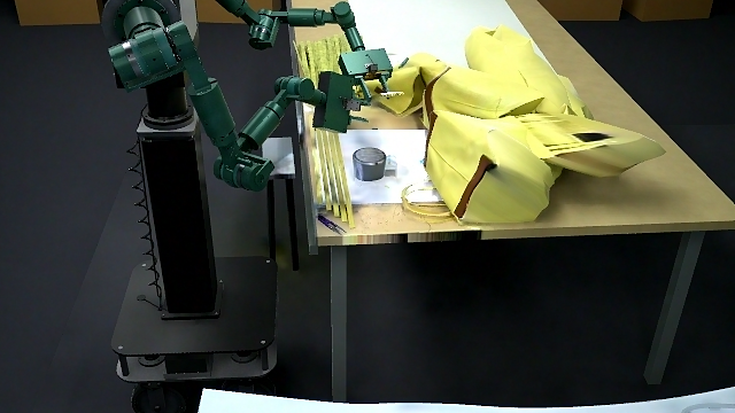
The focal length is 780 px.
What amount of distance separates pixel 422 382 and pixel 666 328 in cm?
82.7

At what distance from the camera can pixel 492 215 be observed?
2151 mm

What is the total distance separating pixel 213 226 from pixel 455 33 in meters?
1.377

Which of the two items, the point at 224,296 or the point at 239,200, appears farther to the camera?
the point at 239,200

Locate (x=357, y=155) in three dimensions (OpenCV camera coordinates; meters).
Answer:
(-0.029, -0.154, 2.349)

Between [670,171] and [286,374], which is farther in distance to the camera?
[286,374]

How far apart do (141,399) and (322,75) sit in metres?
1.182

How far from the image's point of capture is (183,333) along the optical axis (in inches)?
91.15

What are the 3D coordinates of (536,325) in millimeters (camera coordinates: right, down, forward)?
(638, 448, 2944)

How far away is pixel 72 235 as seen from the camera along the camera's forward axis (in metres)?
3.399

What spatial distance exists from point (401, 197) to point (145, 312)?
34.10 inches

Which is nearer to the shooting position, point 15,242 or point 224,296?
point 224,296

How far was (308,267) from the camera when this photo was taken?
3228 millimetres

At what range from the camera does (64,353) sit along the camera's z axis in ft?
9.098

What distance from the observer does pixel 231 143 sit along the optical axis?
5.665 ft

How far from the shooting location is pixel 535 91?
245.7 cm

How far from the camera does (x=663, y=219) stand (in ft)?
7.220
